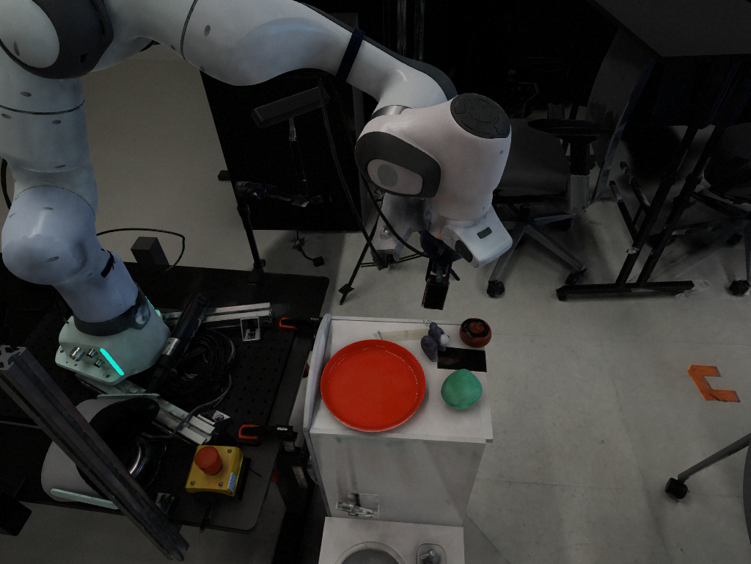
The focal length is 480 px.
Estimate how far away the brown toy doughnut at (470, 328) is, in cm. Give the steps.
Physical size: about 5.9 cm
Edge pixels: (459, 333), (491, 333)
Size in pixels = 491 - 459 = 32 px
Depth = focal length * physical size / size in pixels = 480 * 5.9 / 32 = 88.5 cm
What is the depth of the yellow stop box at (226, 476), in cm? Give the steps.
Physical size: about 9.8 cm
Edge pixels: (190, 467), (246, 481)
Size in pixels = sqrt((246 - 190)^2 + (481 - 467)^2) = 58 px
Depth = focal length * physical size / size in pixels = 480 * 9.8 / 58 = 81.1 cm
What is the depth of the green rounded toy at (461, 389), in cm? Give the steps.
Physical size: about 6.6 cm
Edge pixels: (447, 404), (475, 376)
Size in pixels = sqrt((475 - 447)^2 + (404 - 376)^2) = 40 px
Depth = focal length * physical size / size in pixels = 480 * 6.6 / 40 = 79.2 cm
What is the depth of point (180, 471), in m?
0.861
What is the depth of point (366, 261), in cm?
229.9
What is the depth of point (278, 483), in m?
1.297
